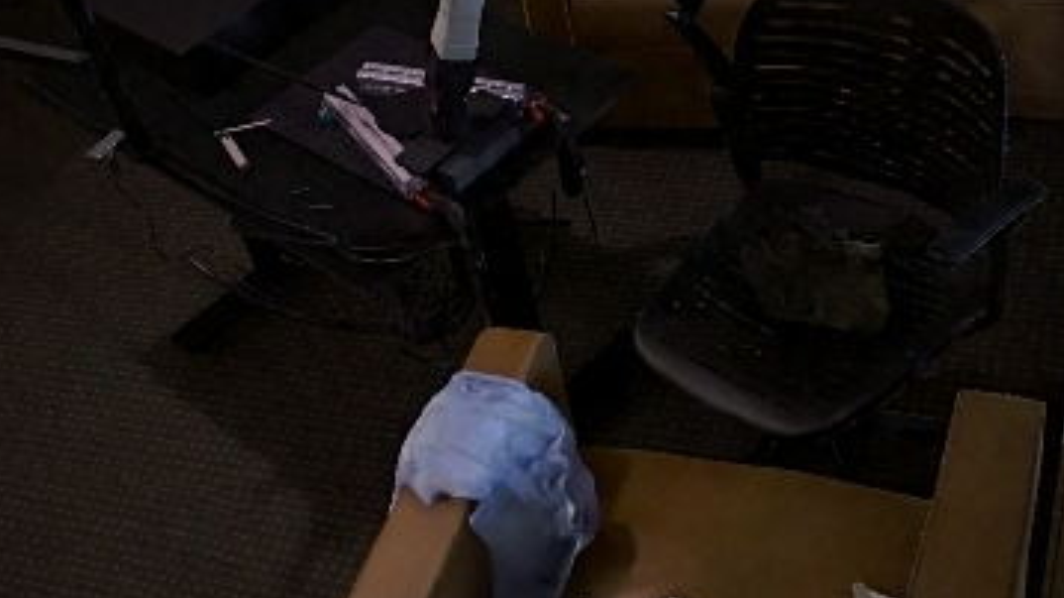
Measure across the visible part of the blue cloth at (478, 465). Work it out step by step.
True span ~ 30.5 cm
Edge pixels: (430, 401), (564, 581)
Apparent span = sqrt((564 - 430)**2 + (581 - 401)**2) = 224 px
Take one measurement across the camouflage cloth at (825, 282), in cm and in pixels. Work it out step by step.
True span ~ 24.5 cm
Edge pixels: (755, 289), (915, 274)
Apparent span = sqrt((915 - 755)**2 + (289 - 274)**2) = 161 px
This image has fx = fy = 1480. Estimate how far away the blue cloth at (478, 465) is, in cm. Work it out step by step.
Distance = focal length * true span / apparent span = 1480 * 30.5 / 224 = 201.5 cm
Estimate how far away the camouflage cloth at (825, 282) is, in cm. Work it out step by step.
Distance = focal length * true span / apparent span = 1480 * 24.5 / 161 = 225.2 cm
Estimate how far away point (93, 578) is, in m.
2.865
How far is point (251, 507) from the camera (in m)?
2.911
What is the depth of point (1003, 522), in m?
1.751
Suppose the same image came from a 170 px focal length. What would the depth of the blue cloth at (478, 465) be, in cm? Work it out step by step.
Distance = focal length * true span / apparent span = 170 * 30.5 / 224 = 23.1 cm
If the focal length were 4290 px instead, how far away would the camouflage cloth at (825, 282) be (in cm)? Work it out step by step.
Distance = focal length * true span / apparent span = 4290 * 24.5 / 161 = 652.8 cm
